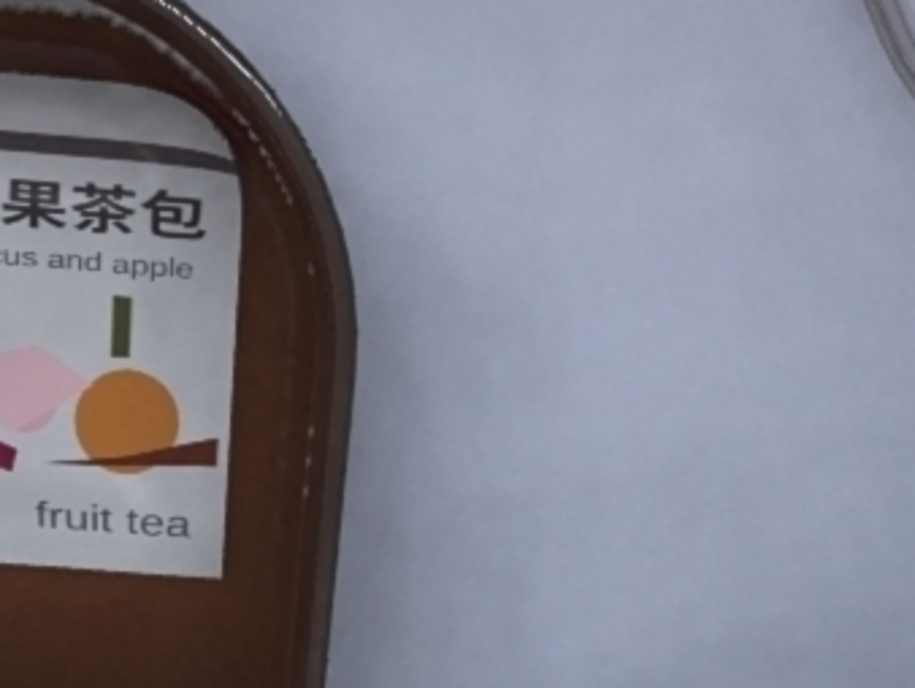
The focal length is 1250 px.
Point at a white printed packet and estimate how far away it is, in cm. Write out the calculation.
Pixel: (98, 380)
Opposite edges: (17, 562), (45, 76)
Apparent span = √((45 - 17)² + (562 - 76)²) = 487 px
Real span ≈ 8.6 cm
Depth = focal length × real span / apparent span = 1250 × 8.6 / 487 = 22.1 cm
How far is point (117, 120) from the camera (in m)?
0.215
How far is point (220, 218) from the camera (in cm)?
22.0
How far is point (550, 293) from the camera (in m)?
0.232
